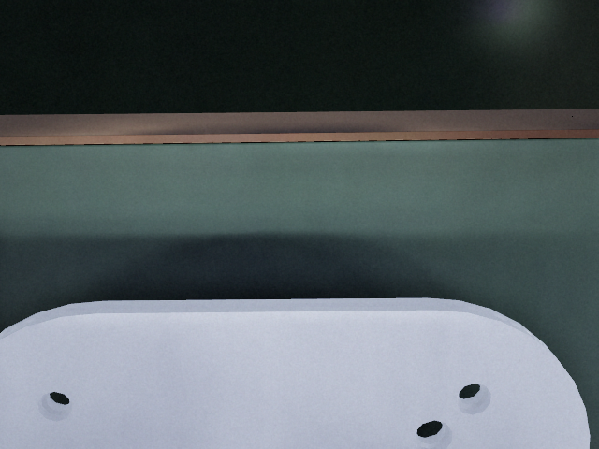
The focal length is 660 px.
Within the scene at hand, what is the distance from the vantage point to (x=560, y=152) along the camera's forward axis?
0.10 m

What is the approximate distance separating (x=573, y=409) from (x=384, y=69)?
0.81 metres

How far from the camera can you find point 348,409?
86 millimetres

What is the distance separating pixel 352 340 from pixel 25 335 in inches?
1.59

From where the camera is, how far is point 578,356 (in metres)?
0.11

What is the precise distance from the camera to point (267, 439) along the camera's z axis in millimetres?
87

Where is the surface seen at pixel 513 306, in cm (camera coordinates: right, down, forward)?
(3.5, 1.3, 10.6)

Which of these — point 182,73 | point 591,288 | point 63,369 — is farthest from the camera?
point 182,73

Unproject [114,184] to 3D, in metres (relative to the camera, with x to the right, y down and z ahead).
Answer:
(-0.027, -0.006, 0.097)

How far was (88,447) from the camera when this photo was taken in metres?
0.09

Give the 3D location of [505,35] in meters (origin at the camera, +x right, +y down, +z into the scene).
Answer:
(0.268, -0.246, 0.852)

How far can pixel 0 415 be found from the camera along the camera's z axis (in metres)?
0.08

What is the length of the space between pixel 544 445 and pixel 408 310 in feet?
0.09

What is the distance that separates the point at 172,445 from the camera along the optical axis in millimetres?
86

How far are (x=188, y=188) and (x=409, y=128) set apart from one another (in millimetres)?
35

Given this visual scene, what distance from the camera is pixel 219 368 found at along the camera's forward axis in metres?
0.08

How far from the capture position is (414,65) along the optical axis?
2.811 ft

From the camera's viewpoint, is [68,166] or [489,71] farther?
[489,71]

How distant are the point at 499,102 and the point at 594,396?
819mm

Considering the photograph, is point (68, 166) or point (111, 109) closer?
point (68, 166)

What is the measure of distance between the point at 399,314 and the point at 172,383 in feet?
0.10

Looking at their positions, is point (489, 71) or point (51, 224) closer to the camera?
point (51, 224)

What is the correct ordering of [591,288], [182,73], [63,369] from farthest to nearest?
[182,73]
[591,288]
[63,369]
